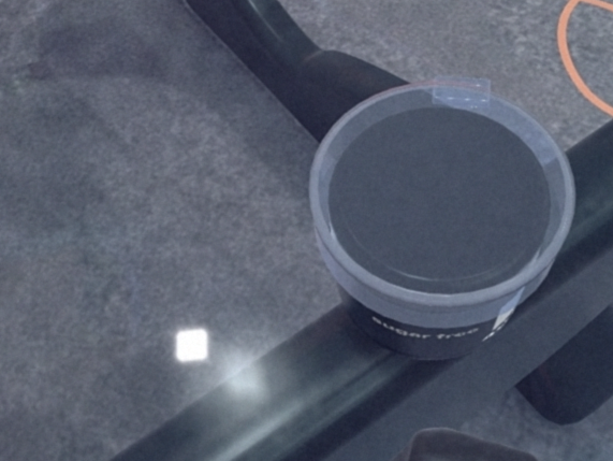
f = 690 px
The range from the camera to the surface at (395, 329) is 19.8 centimeters.
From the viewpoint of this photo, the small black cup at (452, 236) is 17.2 centimeters away.
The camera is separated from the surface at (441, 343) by 20.0 centimeters.
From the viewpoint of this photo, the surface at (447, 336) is 19.6 centimeters away.
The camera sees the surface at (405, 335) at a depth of 19.9 centimeters.
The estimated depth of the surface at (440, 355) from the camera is 21.0 centimeters.
